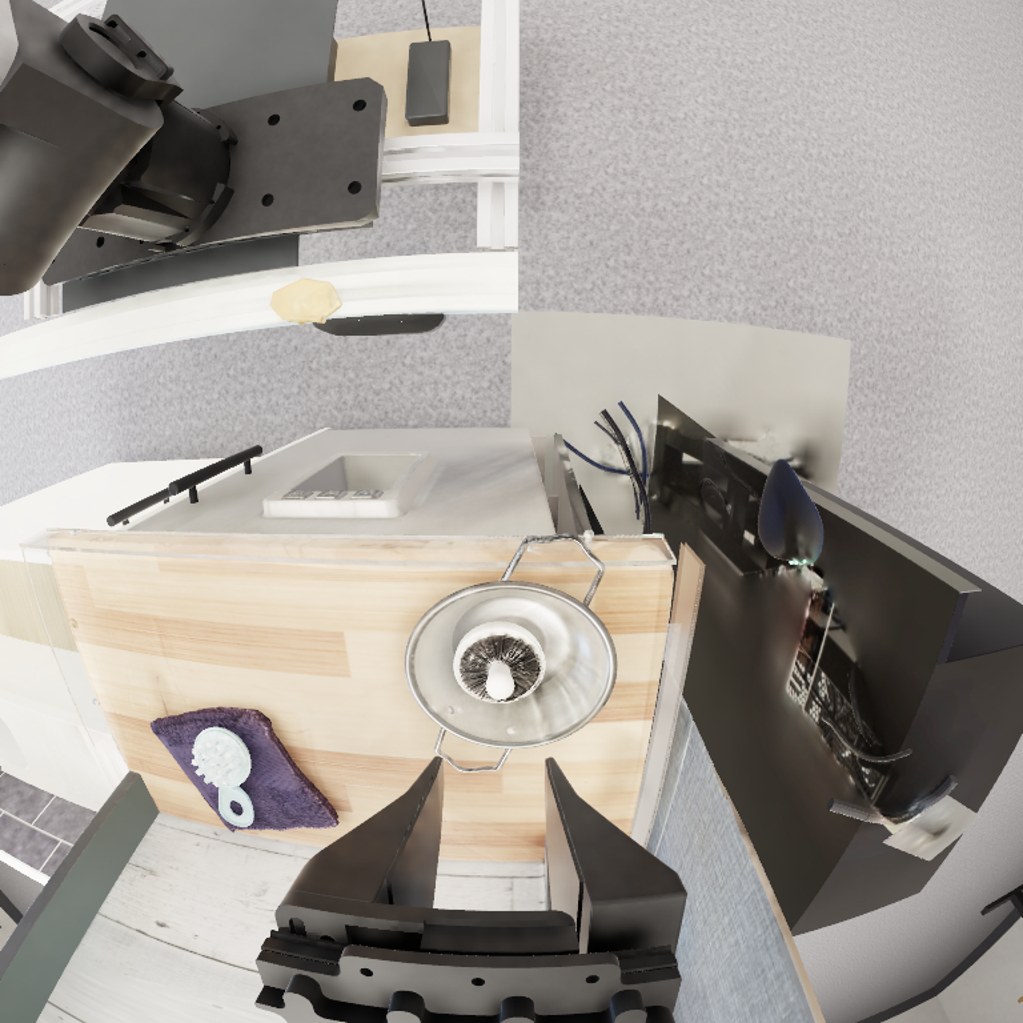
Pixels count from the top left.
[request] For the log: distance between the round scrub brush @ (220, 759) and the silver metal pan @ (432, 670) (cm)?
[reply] Approx. 16.2 centimetres.
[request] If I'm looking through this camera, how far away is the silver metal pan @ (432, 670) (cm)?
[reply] Approx. 26.3 centimetres.
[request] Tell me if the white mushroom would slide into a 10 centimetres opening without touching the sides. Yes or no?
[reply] Yes.
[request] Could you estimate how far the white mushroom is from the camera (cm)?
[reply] Approx. 24.7 centimetres.
